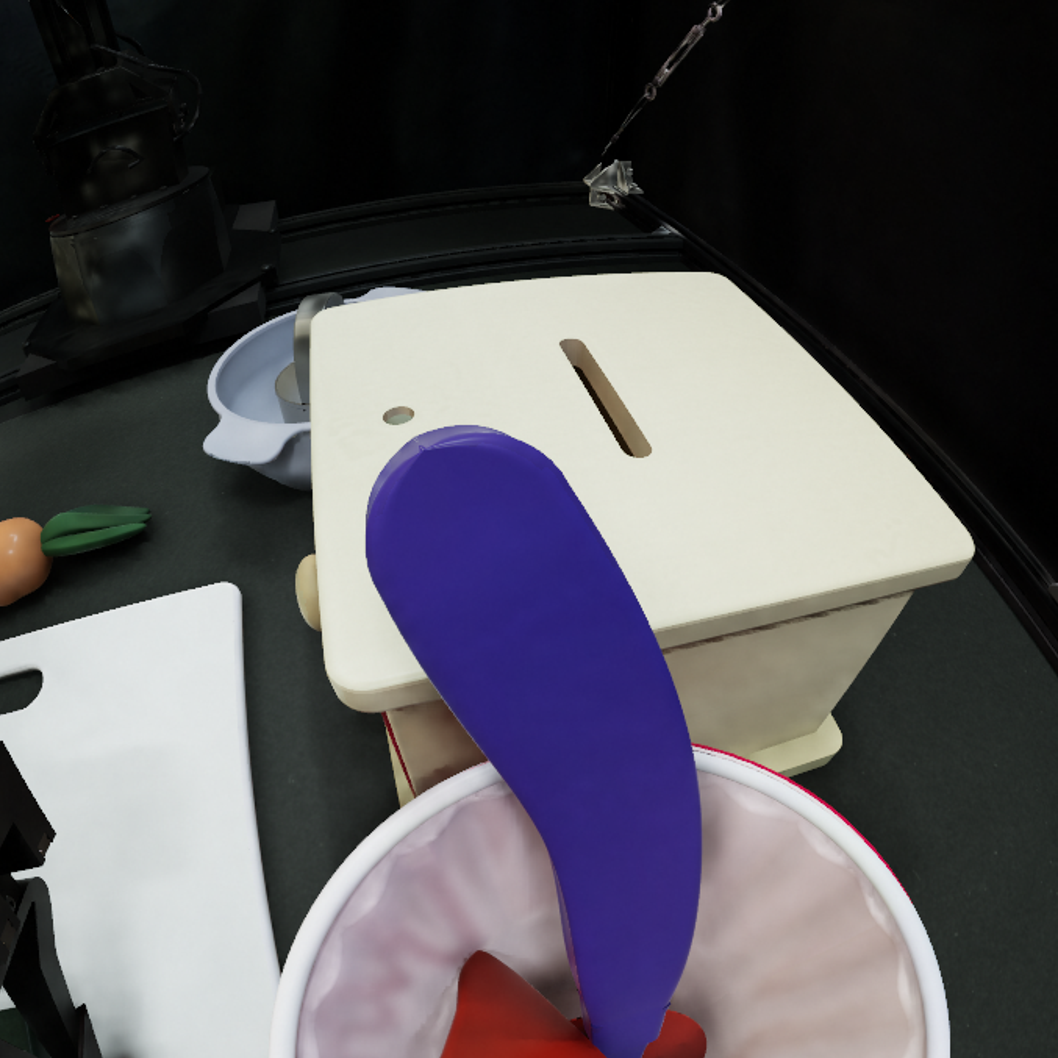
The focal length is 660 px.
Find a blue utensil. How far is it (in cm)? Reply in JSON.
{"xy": [574, 743], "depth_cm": 8.5}
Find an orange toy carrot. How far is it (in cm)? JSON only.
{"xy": [22, 566], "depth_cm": 23.3}
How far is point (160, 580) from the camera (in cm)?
26.1
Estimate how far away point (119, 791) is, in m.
0.196
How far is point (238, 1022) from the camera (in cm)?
15.6
